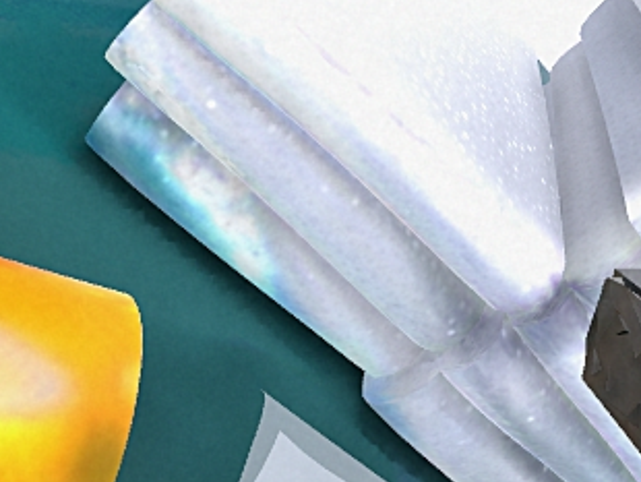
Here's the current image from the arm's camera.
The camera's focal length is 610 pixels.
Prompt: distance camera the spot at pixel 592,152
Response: Roughly 12.2 inches

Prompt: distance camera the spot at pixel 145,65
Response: Roughly 8.6 inches

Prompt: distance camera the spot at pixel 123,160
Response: Roughly 10.1 inches

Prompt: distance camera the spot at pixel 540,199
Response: Roughly 11.0 inches

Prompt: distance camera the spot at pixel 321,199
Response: Roughly 9.6 inches

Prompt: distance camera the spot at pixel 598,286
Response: Roughly 9.2 inches

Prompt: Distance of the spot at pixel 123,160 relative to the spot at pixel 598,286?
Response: Roughly 8.3 inches

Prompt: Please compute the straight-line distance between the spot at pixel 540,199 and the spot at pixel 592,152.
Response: Roughly 2.4 inches

